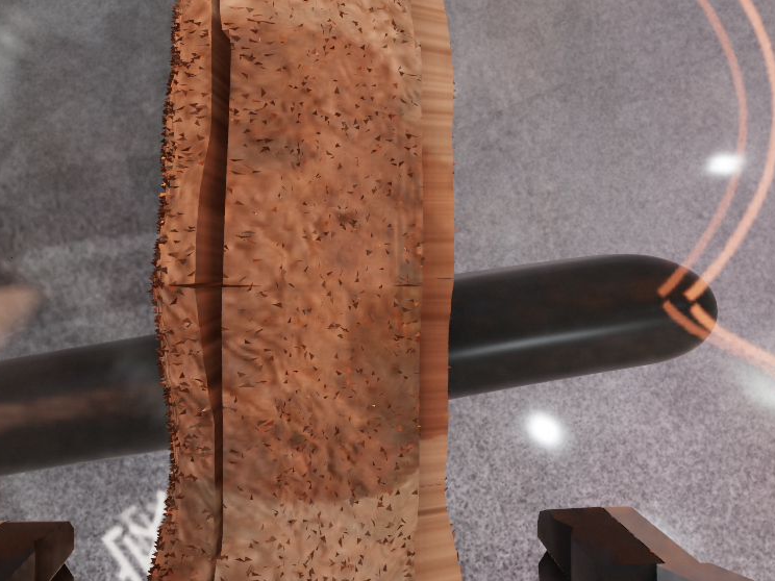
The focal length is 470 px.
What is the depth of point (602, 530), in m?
0.072
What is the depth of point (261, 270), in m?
0.087
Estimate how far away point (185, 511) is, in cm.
9.5
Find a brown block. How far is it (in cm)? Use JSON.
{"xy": [351, 105], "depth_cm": 9.1}
